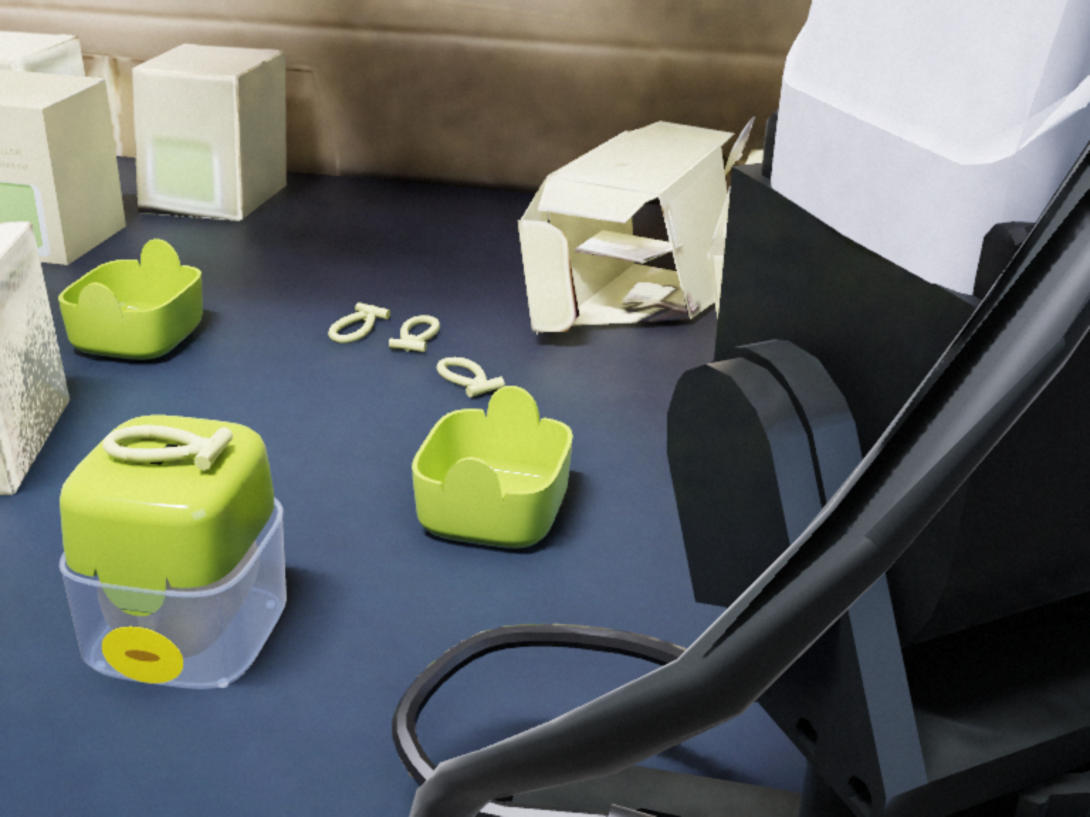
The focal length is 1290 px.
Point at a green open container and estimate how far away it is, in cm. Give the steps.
Position in the image: (497, 463)
Endpoints: (416, 455), (568, 474)
Span in pixels = √((568 − 416)² + (474 − 455)²) = 153 px
Physical span ≈ 4.5 cm
Distance = focal length × physical span ÷ span in pixels = 1290 × 4.5 ÷ 153 = 37.9 cm
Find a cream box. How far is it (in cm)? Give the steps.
Position in the image: (217, 165)
Endpoints: (208, 45), (210, 218)
Span in pixels = √((210 − 208)² + (218 − 45)²) = 173 px
Physical span ≈ 8.4 cm
Distance = focal length × physical span ÷ span in pixels = 1290 × 8.4 ÷ 173 = 62.6 cm
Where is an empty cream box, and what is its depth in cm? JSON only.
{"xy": [598, 227], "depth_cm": 53.6}
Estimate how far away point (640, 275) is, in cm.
54.7
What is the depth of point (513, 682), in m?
0.321
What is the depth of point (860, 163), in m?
0.173
